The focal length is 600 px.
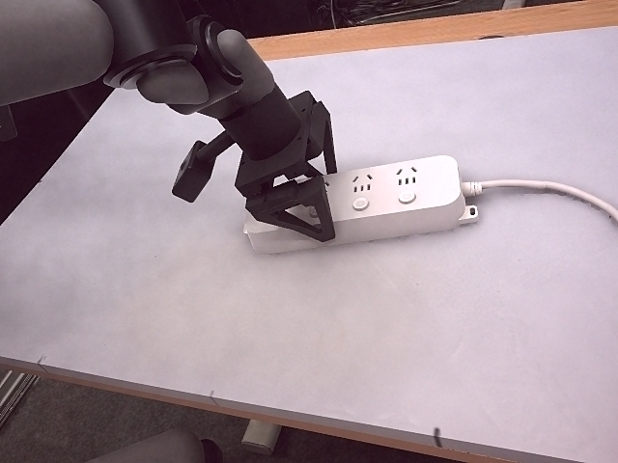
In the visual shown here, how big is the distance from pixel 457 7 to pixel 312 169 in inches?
70.95

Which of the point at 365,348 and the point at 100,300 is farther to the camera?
the point at 100,300

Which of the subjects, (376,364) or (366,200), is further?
(366,200)

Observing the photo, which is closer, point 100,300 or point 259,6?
point 100,300

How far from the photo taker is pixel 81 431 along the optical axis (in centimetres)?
135.2

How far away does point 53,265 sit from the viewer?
66.8cm

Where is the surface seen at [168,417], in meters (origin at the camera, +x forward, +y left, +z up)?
(1.308, 0.307, -0.406)

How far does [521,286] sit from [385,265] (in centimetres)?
11.5

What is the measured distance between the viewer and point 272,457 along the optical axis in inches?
45.99

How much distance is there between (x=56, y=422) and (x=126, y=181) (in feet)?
2.956

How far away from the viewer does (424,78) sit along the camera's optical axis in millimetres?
701

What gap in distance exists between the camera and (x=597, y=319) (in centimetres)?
42.9

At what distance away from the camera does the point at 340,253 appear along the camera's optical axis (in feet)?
1.808

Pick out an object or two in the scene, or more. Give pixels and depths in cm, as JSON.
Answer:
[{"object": "white power strip", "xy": [435, 207], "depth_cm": 51.3}]

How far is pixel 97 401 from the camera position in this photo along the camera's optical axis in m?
1.398

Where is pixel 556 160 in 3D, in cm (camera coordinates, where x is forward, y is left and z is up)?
(54.9, -22.7, 6.5)

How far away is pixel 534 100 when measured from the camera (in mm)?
615

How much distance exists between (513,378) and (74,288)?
0.445m
